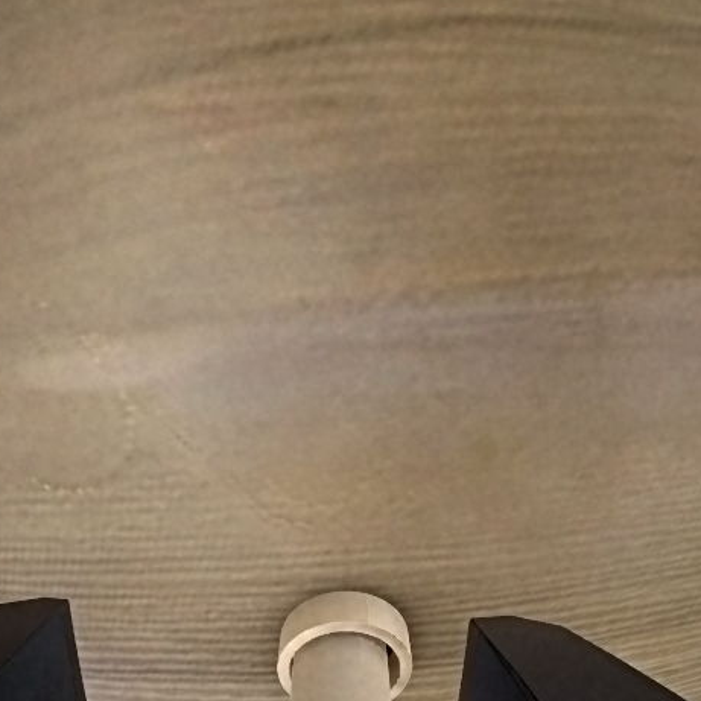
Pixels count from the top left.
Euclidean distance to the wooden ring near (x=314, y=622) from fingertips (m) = 0.099
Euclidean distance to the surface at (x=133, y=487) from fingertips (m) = 0.108
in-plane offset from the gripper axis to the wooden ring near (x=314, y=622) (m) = 0.009 right, 0.040 down
